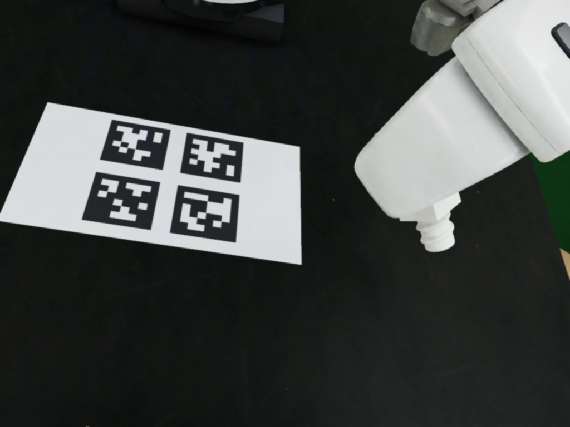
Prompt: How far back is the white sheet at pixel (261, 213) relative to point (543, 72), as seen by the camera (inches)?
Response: 9.1 inches farther.

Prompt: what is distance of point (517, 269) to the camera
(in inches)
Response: Depth: 19.4 inches.

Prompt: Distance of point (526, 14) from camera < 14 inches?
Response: yep

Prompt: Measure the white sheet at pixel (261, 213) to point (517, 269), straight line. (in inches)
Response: Approximately 8.3 inches.

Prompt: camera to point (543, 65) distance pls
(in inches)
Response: The camera is 9.4 inches from point (543, 65).

